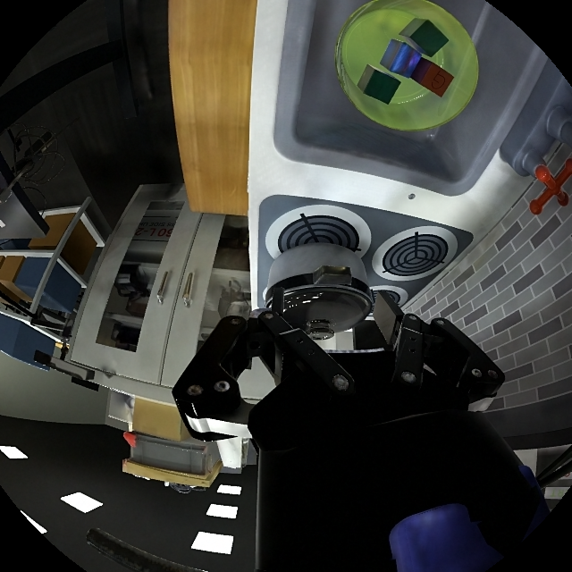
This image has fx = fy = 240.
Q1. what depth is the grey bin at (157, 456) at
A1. 58 cm

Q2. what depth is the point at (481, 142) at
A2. 13 cm

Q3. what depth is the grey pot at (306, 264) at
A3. 24 cm

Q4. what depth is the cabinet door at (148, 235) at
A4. 96 cm

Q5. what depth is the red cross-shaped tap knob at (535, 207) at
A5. 10 cm

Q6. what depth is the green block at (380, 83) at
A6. 13 cm

